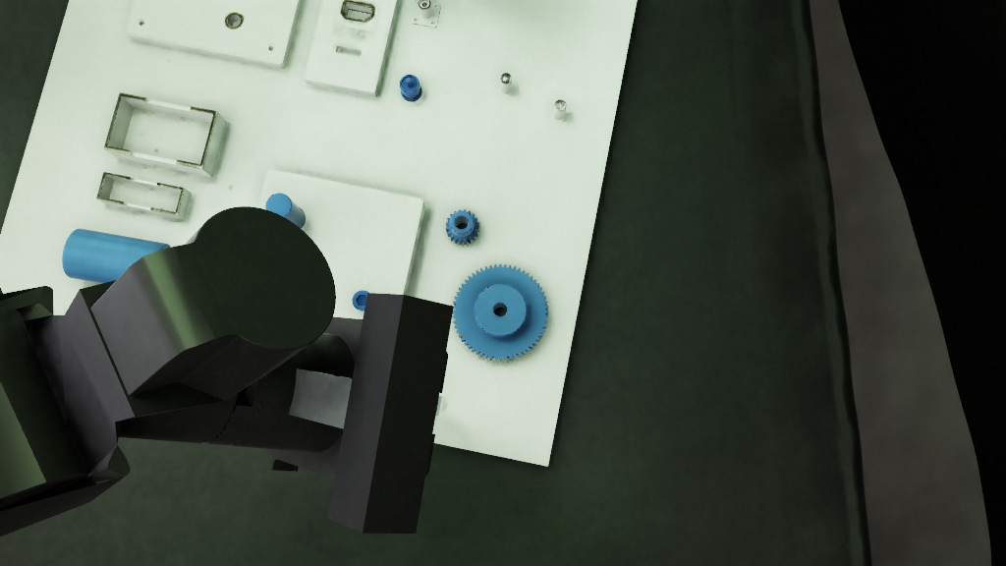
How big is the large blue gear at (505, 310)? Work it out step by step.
Actual span ~ 6.0 cm
Opposite edges: (456, 330), (543, 295)
Span in pixels = sqrt((543 - 456)**2 + (330 - 295)**2) = 94 px
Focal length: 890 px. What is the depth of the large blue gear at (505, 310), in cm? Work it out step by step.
Distance = focal length * actual span / span in pixels = 890 * 6.0 / 94 = 56.8 cm
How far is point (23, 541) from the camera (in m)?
0.563
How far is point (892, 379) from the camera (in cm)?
132.1
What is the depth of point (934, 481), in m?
1.298
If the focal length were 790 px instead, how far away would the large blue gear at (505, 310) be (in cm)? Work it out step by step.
Distance = focal length * actual span / span in pixels = 790 * 6.0 / 94 = 50.4 cm
